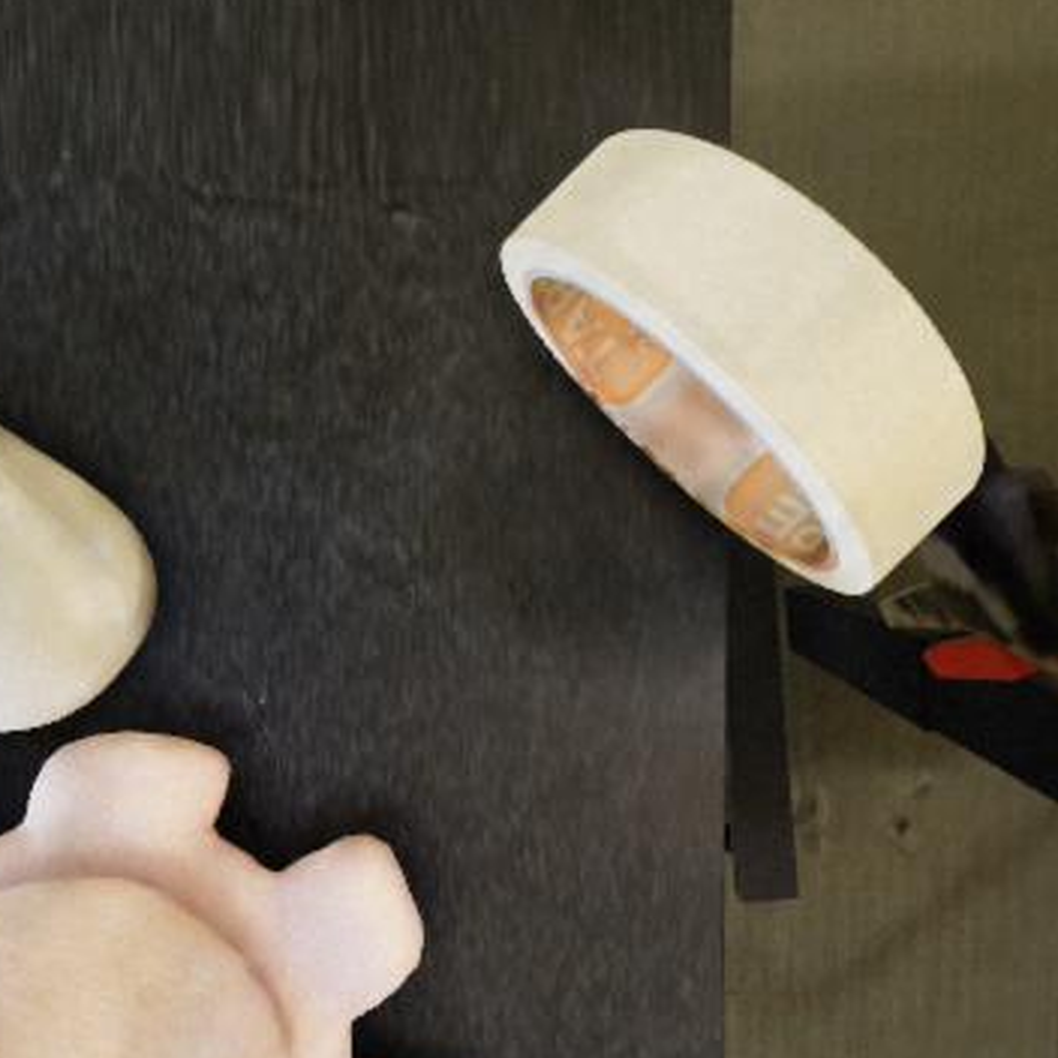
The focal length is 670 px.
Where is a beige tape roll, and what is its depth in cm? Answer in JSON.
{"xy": [837, 389], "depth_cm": 8.6}
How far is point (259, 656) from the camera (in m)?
0.18
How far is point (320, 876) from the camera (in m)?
0.16
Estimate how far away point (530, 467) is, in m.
0.18
